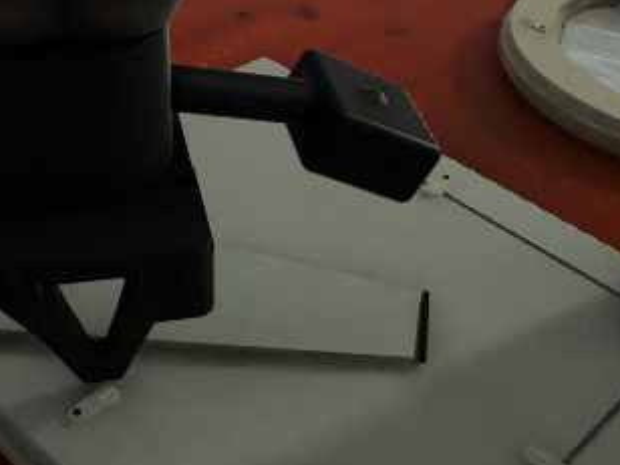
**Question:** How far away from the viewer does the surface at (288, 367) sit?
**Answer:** about 360 mm

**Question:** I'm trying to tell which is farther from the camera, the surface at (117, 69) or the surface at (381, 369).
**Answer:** the surface at (381, 369)

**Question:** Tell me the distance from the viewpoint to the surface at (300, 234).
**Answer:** about 423 mm

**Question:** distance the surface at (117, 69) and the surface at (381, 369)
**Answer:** about 172 mm

